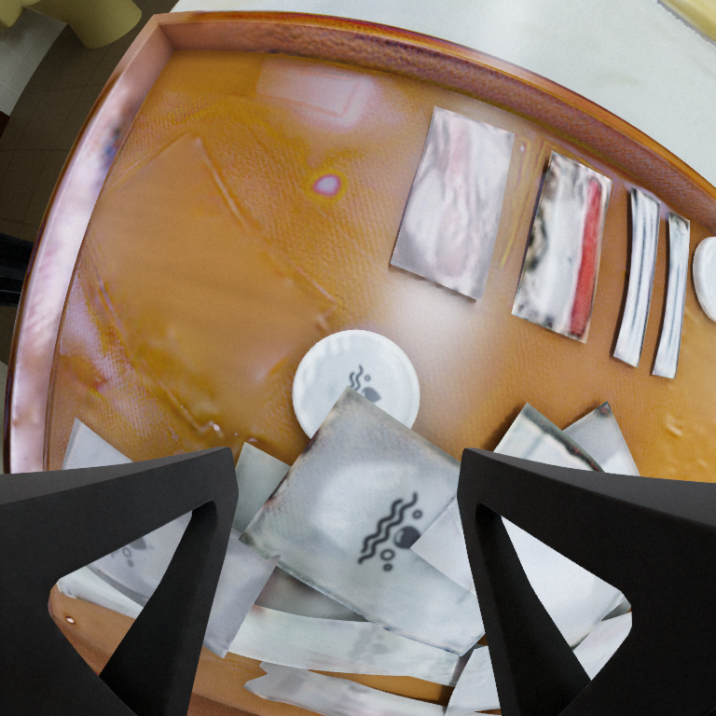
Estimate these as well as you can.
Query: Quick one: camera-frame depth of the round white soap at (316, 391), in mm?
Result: 122 mm
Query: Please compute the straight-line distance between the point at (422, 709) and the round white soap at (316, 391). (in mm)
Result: 178 mm
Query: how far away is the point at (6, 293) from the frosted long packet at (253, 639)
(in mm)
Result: 542 mm
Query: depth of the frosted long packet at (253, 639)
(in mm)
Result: 124 mm
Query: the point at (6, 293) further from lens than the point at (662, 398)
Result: Yes
